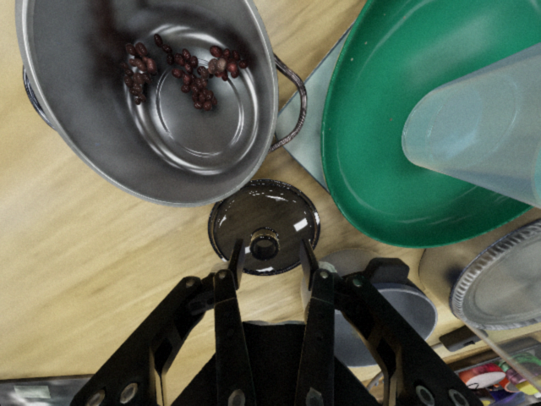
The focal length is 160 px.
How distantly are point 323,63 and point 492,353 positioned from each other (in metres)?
0.833

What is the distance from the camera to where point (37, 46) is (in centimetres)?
7.4

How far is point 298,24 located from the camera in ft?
0.366

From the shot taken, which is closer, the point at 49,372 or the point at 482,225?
the point at 482,225

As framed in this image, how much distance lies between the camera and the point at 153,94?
0.124m

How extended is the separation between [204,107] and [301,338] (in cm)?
15.5

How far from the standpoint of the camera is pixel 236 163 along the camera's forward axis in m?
0.144

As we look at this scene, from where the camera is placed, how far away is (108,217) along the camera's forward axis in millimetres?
165

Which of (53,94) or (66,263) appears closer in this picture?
(53,94)

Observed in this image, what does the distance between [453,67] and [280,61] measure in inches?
4.51

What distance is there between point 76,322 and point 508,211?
0.503m

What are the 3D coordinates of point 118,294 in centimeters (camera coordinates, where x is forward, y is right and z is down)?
(20.8, -19.9, 12.0)

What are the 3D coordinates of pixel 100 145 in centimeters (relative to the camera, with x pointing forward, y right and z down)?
(10.1, -10.8, -3.6)

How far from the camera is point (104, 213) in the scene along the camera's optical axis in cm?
16.3

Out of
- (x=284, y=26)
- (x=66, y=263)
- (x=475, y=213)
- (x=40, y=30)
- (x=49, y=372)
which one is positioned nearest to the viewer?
(x=40, y=30)

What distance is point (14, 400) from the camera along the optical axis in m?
0.295

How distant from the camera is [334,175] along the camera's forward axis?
122 mm
